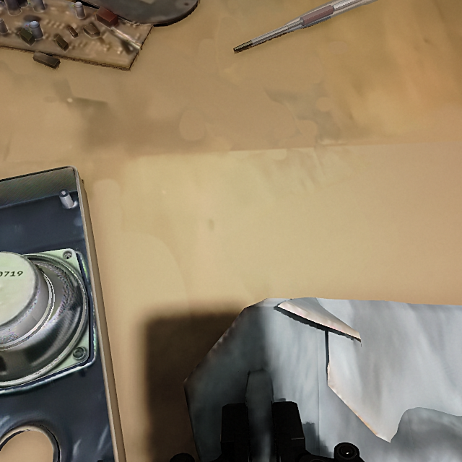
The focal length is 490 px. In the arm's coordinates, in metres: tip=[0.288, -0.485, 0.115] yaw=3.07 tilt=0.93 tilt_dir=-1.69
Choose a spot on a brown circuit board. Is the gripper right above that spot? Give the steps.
Brown circuit board: pixel (116, 39)
Spot straight below the gripper: (253, 433)
Gap right in the picture ≈ -0.078 m
Gap up in the picture ≈ 0.267 m
Picture right, in the arm's axes = (cos(yaw), sin(yaw)) = (cos(3.07), sin(3.07)) = (-0.997, 0.072)
Picture up, in the arm's axes = (-sin(yaw), cos(yaw)) = (-0.072, -0.997)
Move = gap right · picture right + gap up · picture up = -0.078 · (-0.997, 0.072) + 0.267 · (-0.072, -0.997) = (0.059, -0.272) m
Target = tip + move = (0.288, -0.485) + (0.059, -0.272) = (0.347, -0.757) m
Distance to move = √(0.059² + (-0.272)²) = 0.278 m
Lined up (within 0.02 m)? 0.278 ≥ 0.02, so no
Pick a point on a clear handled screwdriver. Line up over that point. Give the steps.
Clear handled screwdriver: pixel (339, 7)
Spot straight below the gripper: (253, 433)
Gap right in the picture ≈ 0.084 m
Gap up in the picture ≈ 0.290 m
Picture right, in the arm's axes = (cos(yaw), sin(yaw)) = (cos(3.07), sin(3.07)) = (-0.997, 0.072)
Picture up, in the arm's axes = (-sin(yaw), cos(yaw)) = (-0.072, -0.997)
Move = gap right · picture right + gap up · picture up = 0.084 · (-0.997, 0.072) + 0.290 · (-0.072, -0.997) = (-0.105, -0.283) m
Target = tip + move = (0.288, -0.485) + (-0.105, -0.283) = (0.183, -0.768) m
Distance to move = √((-0.105)² + (-0.283)²) = 0.302 m
Lined up to begin with (within 0.02 m)? 0.302 ≥ 0.02, so no
